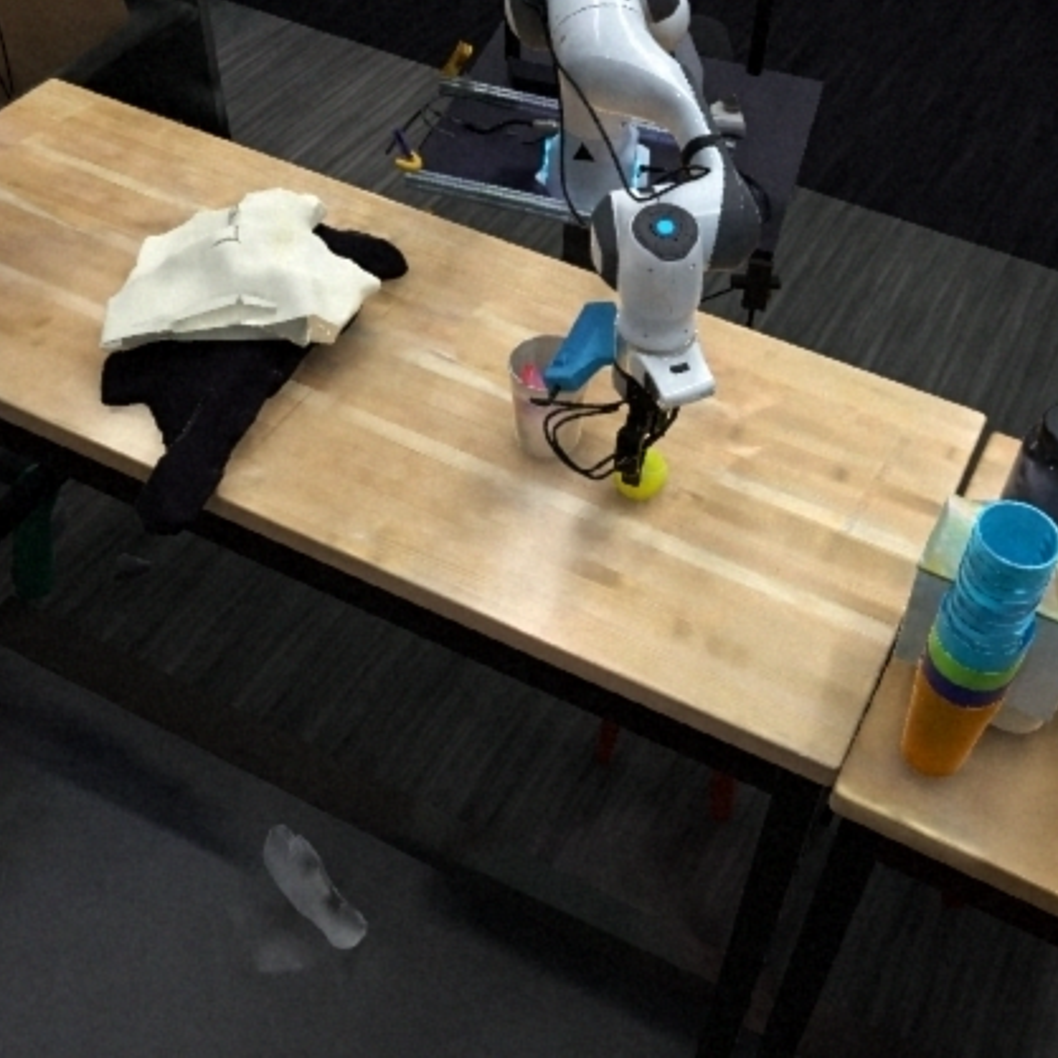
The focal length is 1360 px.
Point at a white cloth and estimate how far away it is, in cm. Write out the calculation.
Position in the image: (232, 280)
Edge pixels: (129, 271), (357, 265)
Apparent size = √((357 − 129)² + (271 − 265)²) = 228 px
Physical size ≈ 30.4 cm
Depth = focal length × physical size ÷ apparent size = 1360 × 30.4 ÷ 228 = 181.3 cm
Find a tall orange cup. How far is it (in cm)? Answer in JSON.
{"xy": [945, 744], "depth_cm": 134.1}
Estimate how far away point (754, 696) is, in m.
1.451
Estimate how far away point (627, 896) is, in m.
2.352
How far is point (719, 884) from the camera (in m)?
2.378
